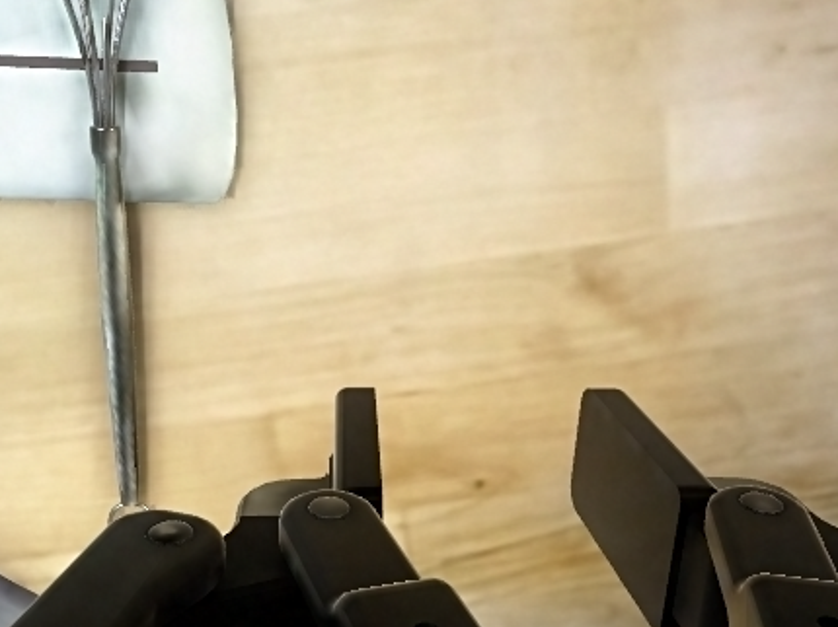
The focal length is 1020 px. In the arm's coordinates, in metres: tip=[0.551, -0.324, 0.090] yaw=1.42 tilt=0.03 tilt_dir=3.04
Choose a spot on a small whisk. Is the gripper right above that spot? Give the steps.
Small whisk: at (117, 322)
Going straight down, the gripper lands at: (406, 282)
Gap right in the picture ≈ -0.072 m
Gap up in the picture ≈ -0.009 m
Picture right, in the arm's axes = (cos(yaw), sin(yaw)) = (cos(1.42), sin(1.42)) = (0.150, 0.989)
Picture up, in the arm's axes = (-sin(yaw), cos(yaw)) = (-0.989, 0.150)
Move = gap right × picture right + gap up × picture up = -0.072 × (0.150, 0.989) + (-0.009) × (-0.989, 0.150) = (-0.002, -0.073) m
New position = tip + move = (0.551, -0.324) + (-0.002, -0.073) = (0.549, -0.397) m
Distance to move = √((-0.002)² + (-0.073)²) = 0.073 m
Lined up (within 0.02 m)? 0.073 ≥ 0.02, so no
